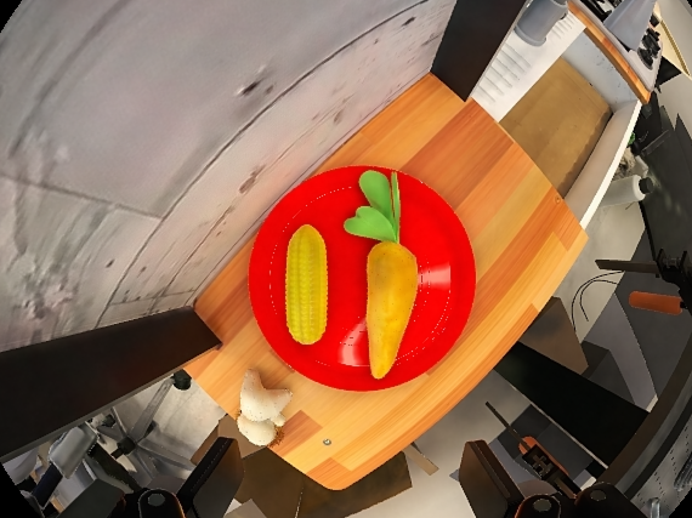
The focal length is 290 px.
- Depth to the yellow corn near (299, 290), please. Reply in plain English.
- Approximately 202 mm.
- Guess how far the white garlic near (255, 410) is from the lens. Reply in plain English.
- 202 mm from the camera.
- Give the depth of the spot at pixel (629, 210) relative to the camera. Reply in plain English.
- I'd say 758 mm.
- how far between the white garlic near (255, 410) and the yellow carrot near (400, 275)
Reply in plain English.
- Around 157 mm.
- Let me check the distance from the spot at pixel (659, 316) to the yellow corn near (299, 290). Reply in plain English.
- It's about 1667 mm.
- What depth does the camera see the spot at pixel (306, 513) at? Reply in plain English.
- The depth is 524 mm.
